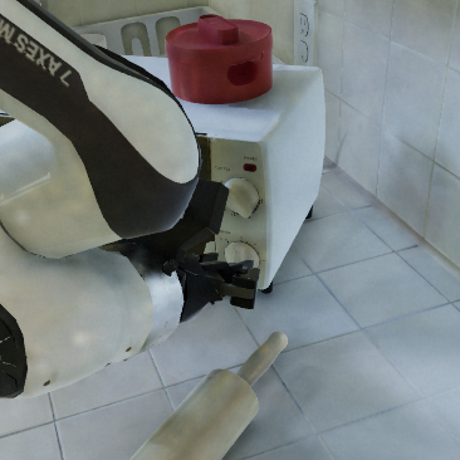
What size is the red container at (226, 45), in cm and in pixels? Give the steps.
Actual span ≈ 11.6 cm
Edges: (167, 59), (272, 59)
Span in pixels = 272 - 167 = 105 px
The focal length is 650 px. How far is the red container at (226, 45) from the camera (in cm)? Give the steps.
Depth = focal length * actual span / span in pixels = 650 * 11.6 / 105 = 71.8 cm
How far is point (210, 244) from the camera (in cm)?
72.9
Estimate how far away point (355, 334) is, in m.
0.696
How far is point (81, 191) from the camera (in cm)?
37.1
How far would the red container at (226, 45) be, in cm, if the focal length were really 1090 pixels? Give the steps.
Depth = focal length * actual span / span in pixels = 1090 * 11.6 / 105 = 120.4 cm
